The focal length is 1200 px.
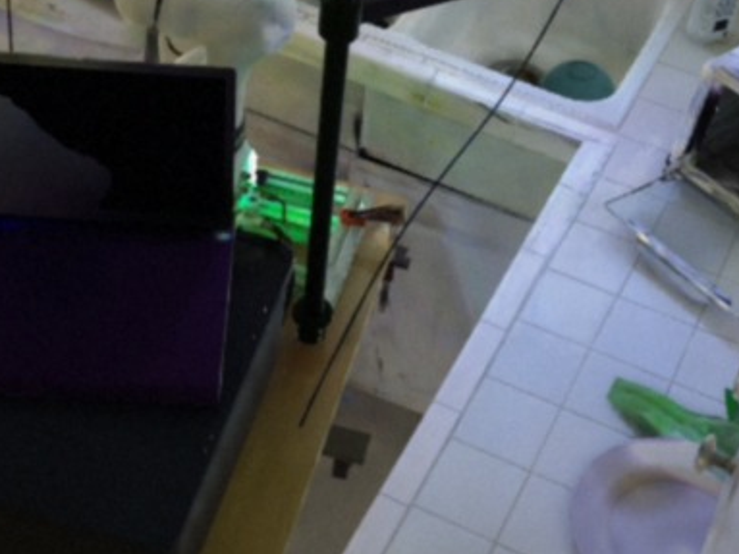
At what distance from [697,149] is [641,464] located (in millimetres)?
559

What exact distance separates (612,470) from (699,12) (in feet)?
3.180

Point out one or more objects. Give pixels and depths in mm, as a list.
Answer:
- open laptop computer (76, 155): 1467 mm
- white soap dispenser bottle (718, 18): 2065 mm

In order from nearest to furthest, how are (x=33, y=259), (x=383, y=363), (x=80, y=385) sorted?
1. (x=80, y=385)
2. (x=33, y=259)
3. (x=383, y=363)

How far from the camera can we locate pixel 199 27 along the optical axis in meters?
1.629

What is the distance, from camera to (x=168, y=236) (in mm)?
1544

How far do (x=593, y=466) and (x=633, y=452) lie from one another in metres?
0.058

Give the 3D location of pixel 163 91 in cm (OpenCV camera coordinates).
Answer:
(-24.0, -21.5, 140.2)

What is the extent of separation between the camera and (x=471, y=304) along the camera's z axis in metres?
2.235

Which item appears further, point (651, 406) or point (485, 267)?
point (485, 267)

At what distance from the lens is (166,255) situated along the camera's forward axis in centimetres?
152.0

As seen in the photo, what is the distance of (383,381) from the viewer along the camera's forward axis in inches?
98.27

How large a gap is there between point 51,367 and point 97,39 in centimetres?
102.9

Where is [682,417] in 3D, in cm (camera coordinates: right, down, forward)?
(38.8, 17.5, 149.7)

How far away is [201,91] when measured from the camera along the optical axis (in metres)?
1.403

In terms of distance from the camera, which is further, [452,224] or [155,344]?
[452,224]

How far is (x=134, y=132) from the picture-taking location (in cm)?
144.4

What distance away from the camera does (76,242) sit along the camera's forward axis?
1521mm
